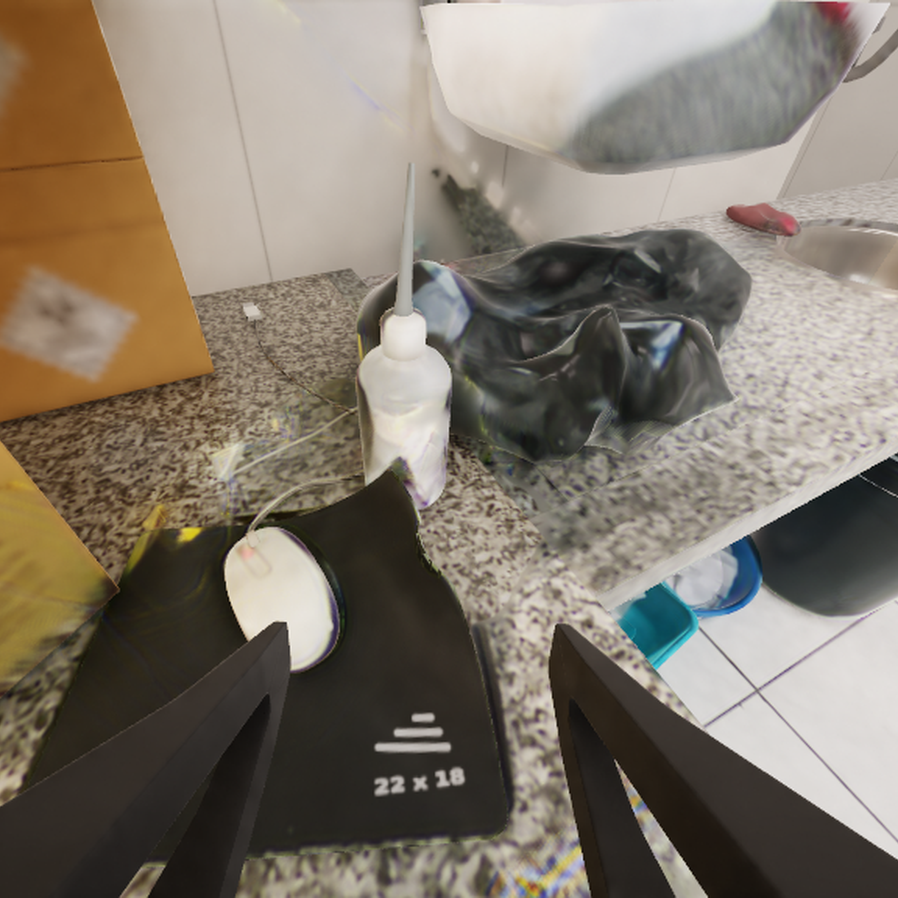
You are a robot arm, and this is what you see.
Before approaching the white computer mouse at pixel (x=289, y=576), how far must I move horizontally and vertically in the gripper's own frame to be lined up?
7.2cm to the left, then 7.8cm down

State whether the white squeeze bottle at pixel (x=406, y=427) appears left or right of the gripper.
Left

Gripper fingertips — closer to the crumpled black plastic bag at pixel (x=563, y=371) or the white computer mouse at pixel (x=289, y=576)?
The white computer mouse

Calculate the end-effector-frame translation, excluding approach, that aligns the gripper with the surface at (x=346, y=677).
3.9cm to the left, then 12.1cm down

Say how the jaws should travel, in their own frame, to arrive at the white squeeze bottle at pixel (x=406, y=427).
1.1cm to the left, then 1.2cm down, then 17.5cm forward

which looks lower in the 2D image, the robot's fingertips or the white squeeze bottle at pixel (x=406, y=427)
The robot's fingertips

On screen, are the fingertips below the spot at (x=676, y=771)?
No

